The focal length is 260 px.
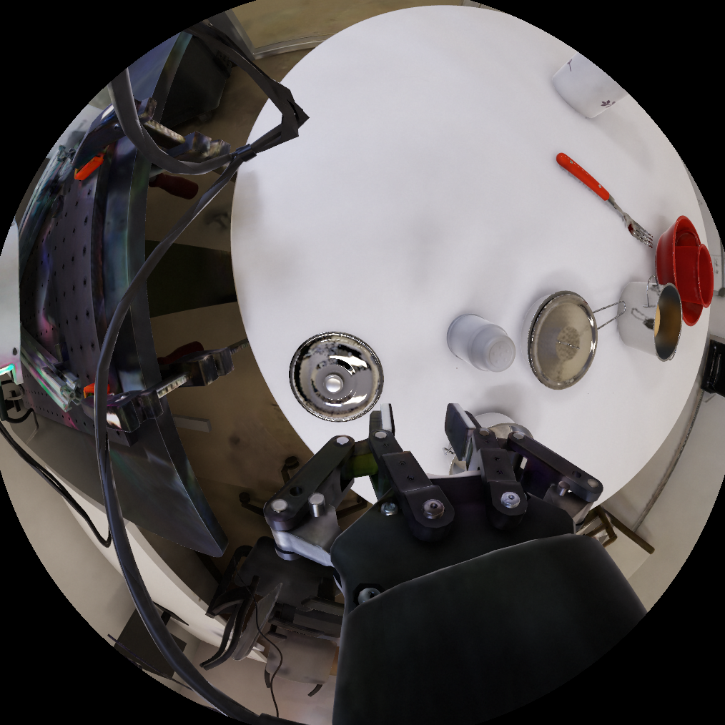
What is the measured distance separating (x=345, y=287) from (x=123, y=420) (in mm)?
203

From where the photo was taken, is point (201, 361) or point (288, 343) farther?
point (288, 343)

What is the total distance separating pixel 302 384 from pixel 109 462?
205 millimetres

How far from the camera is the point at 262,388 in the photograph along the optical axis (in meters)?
1.064

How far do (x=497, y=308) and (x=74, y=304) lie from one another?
387mm

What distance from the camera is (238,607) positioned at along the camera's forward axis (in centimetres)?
64.2

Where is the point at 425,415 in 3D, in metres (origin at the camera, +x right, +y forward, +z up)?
(0.065, 0.261, -0.055)

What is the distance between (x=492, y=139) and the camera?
177 millimetres

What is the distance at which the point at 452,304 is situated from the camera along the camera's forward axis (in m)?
0.229

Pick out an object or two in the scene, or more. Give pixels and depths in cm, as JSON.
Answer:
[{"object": "grey shaker bottle", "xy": [479, 347], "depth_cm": 17.5}, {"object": "tall silver pot", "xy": [638, 294], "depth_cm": 17.5}, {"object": "silver lid", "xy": [324, 362], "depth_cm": 24.1}, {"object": "fork", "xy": [592, 185], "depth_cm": 16.6}]

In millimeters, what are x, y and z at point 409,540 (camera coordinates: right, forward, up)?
(14, 63, -52)

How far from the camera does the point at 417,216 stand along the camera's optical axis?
0.209 metres

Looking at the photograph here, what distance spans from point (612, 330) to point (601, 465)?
231mm

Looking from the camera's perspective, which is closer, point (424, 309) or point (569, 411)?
point (424, 309)

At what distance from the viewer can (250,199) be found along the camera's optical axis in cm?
20.8

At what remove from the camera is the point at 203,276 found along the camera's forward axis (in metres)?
0.312

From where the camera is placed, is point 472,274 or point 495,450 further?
point 472,274

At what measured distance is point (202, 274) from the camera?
310 millimetres
